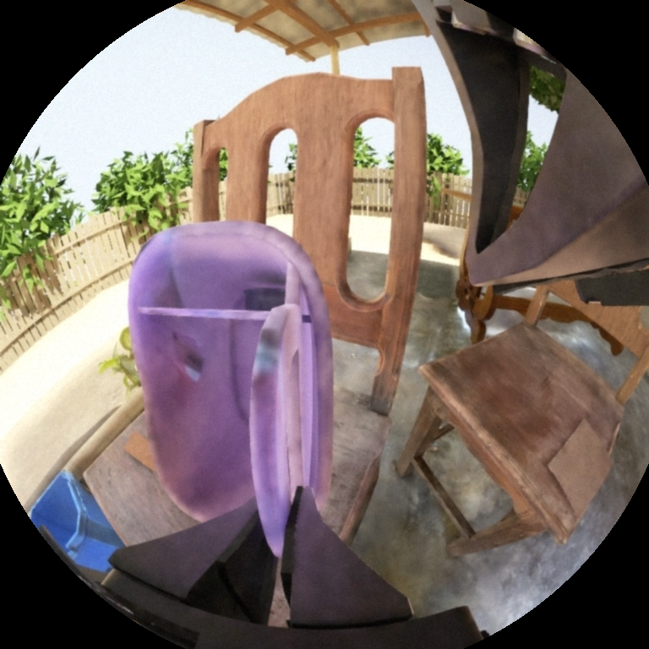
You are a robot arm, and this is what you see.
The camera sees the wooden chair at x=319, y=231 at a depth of 29.7 centimeters.
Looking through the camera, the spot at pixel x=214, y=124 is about 29.5 centimeters away.
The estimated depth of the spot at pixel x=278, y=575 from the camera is 16.8 centimeters.
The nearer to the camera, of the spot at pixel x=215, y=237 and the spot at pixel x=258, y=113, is the spot at pixel x=215, y=237.
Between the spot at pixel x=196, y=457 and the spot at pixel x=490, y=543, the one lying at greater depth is the spot at pixel x=490, y=543.
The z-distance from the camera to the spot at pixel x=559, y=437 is 24.9 centimeters.
